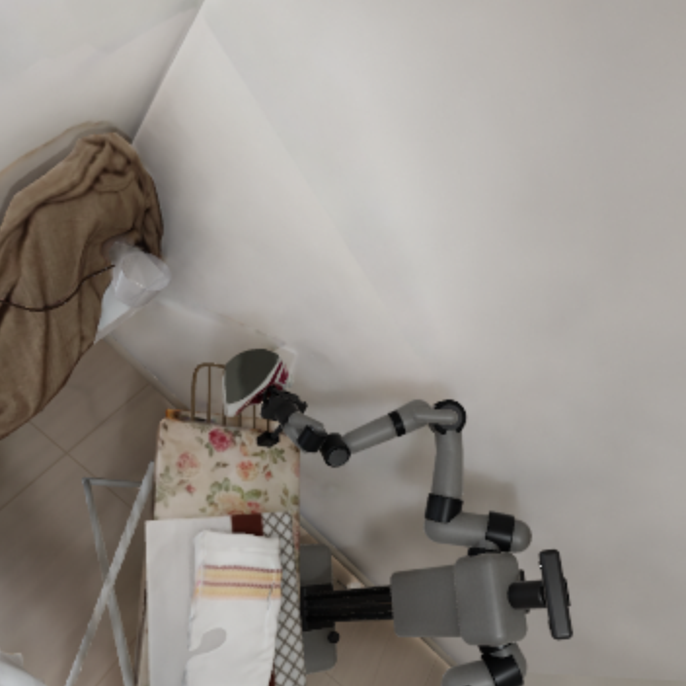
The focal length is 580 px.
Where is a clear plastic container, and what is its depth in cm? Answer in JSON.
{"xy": [147, 281], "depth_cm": 147.4}
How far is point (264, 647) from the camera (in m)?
1.320
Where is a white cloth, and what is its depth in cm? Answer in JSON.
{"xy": [176, 564], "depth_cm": 126.7}
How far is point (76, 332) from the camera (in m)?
1.313
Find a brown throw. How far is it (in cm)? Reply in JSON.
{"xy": [63, 230], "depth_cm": 118.9}
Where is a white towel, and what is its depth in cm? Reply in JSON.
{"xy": [236, 599], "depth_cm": 131.4}
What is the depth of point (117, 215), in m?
1.292
